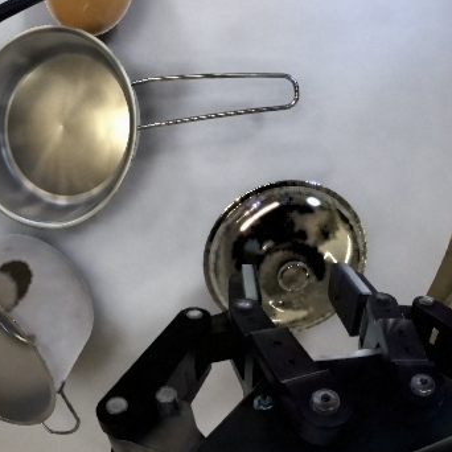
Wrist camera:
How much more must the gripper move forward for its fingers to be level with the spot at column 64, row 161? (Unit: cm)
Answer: 1.6 cm
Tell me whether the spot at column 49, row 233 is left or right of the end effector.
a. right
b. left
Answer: b
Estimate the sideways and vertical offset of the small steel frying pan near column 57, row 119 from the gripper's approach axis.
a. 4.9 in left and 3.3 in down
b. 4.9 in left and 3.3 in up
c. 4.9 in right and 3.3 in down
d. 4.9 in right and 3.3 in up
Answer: b
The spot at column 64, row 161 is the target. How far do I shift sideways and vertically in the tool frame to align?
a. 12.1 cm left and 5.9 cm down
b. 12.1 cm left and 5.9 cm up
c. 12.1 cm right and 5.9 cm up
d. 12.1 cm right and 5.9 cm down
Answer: b
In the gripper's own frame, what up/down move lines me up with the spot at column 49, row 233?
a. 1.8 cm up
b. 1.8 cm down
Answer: a
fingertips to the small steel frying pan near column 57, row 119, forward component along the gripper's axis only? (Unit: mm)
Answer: 16 mm
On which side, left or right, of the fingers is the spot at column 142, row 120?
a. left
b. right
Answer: a
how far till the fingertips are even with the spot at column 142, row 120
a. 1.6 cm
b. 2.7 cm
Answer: a
